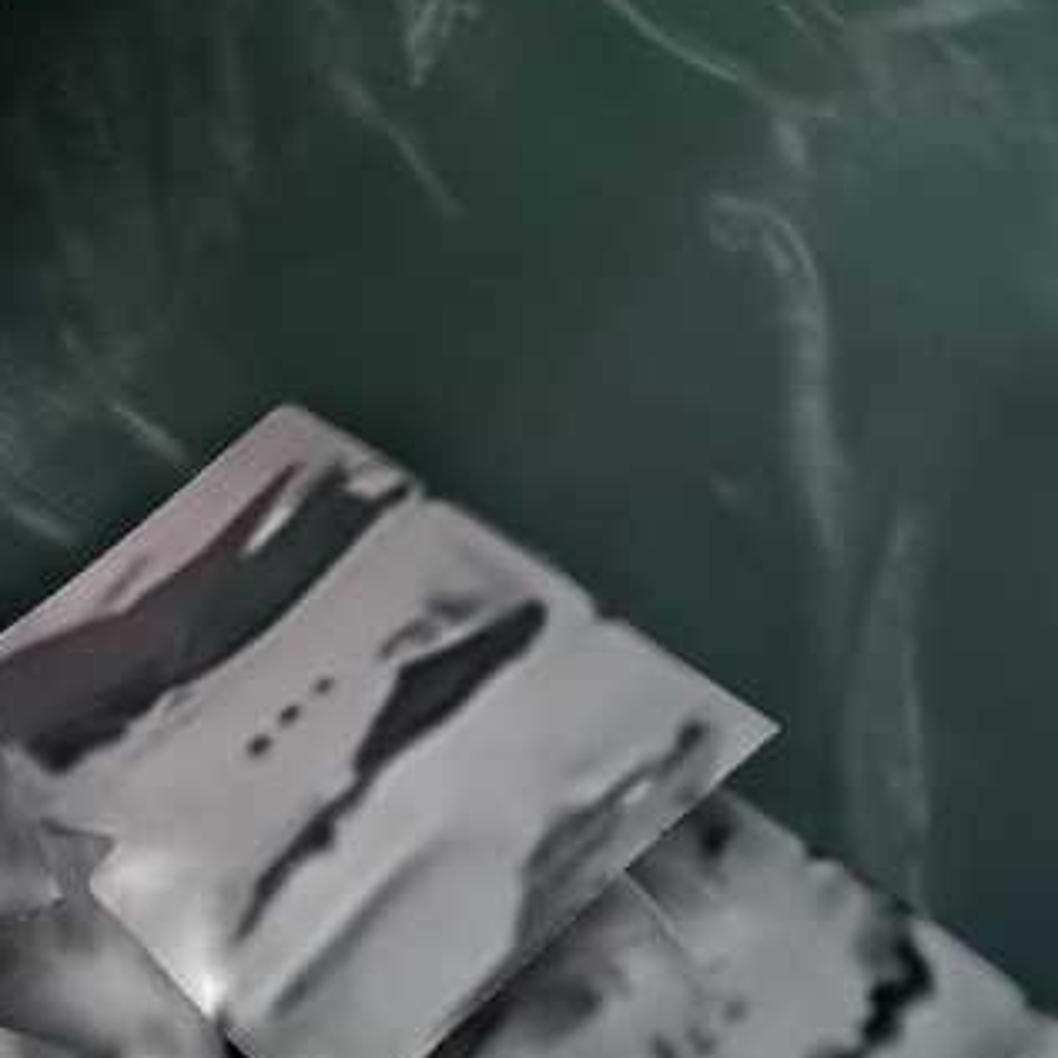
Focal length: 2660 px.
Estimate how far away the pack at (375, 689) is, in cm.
30.8
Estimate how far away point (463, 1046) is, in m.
0.281
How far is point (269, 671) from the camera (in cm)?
30.9
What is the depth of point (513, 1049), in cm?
27.9
